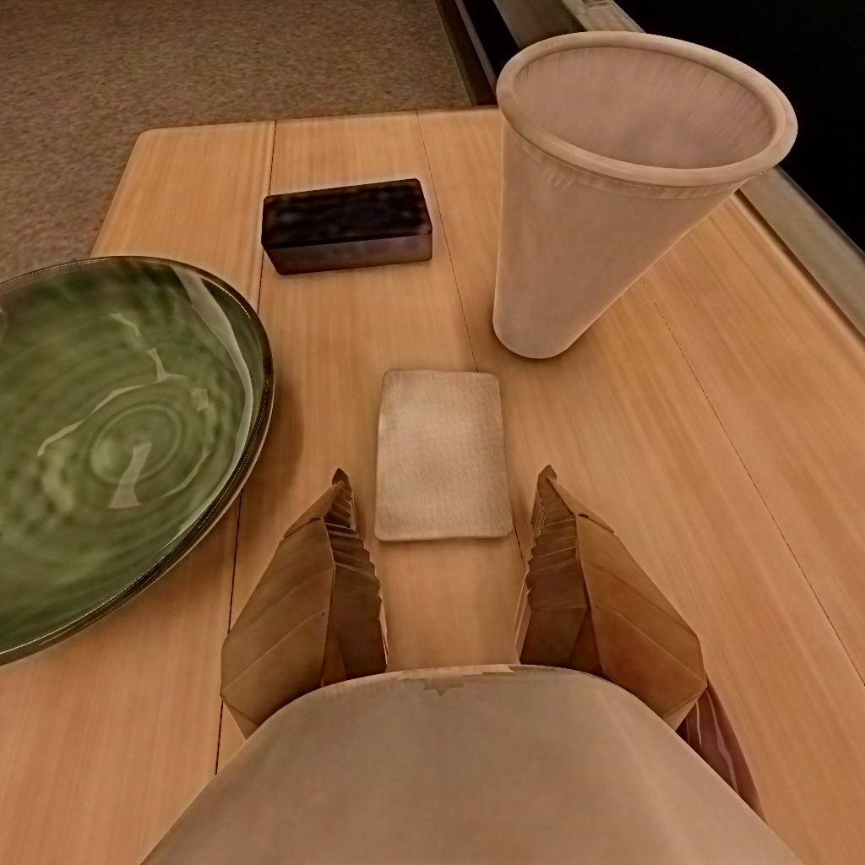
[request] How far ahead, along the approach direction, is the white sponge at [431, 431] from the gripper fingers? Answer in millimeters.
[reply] Looks like 23 millimeters.
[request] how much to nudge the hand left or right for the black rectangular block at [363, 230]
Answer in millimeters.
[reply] For the black rectangular block at [363, 230]: 58 millimeters left.
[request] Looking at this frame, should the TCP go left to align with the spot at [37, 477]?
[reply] yes
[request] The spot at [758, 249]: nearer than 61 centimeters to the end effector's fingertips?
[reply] yes
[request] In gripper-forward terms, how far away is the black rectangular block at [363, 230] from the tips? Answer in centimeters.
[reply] Estimated 13.6 centimeters.
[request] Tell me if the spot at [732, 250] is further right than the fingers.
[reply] yes
